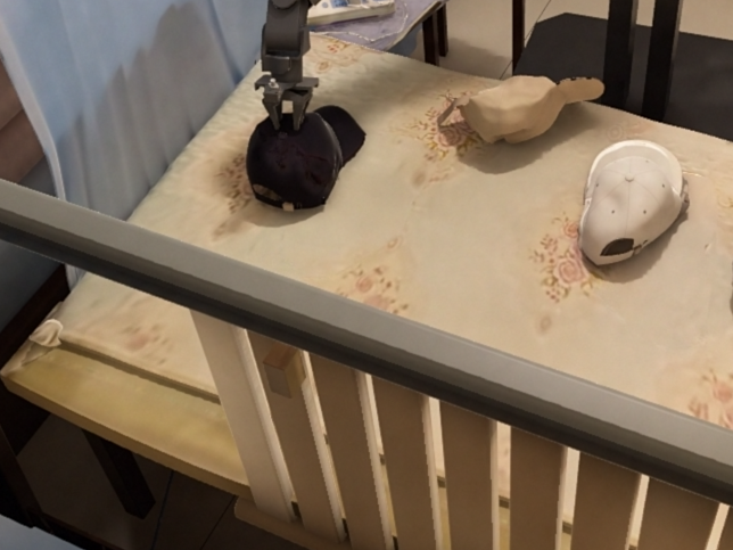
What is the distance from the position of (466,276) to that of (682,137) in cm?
52.4

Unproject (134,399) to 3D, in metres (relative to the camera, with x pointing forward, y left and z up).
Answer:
(1.807, 0.368, -0.197)

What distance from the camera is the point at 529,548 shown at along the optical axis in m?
1.376

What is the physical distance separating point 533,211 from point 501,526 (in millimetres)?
602

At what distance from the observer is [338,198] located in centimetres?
201.9

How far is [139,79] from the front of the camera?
192.3 cm

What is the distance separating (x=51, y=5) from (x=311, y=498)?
794 mm

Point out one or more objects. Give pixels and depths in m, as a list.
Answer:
- white radiator (602, 499): 1.202 m
- black cap (316, 153): 1.951 m
- beige cap (532, 107): 1.955 m

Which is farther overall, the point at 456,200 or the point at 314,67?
the point at 314,67

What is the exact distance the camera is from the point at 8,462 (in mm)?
2051

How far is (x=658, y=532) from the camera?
3.927 feet

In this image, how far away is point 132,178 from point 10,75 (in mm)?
479

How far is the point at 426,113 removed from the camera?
7.034ft

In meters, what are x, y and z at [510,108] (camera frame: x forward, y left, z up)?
(1.951, -0.258, 0.297)

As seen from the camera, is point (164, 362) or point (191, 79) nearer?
point (164, 362)

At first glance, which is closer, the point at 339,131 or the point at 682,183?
the point at 682,183

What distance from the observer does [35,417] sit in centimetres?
236.5

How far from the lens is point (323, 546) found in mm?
1682
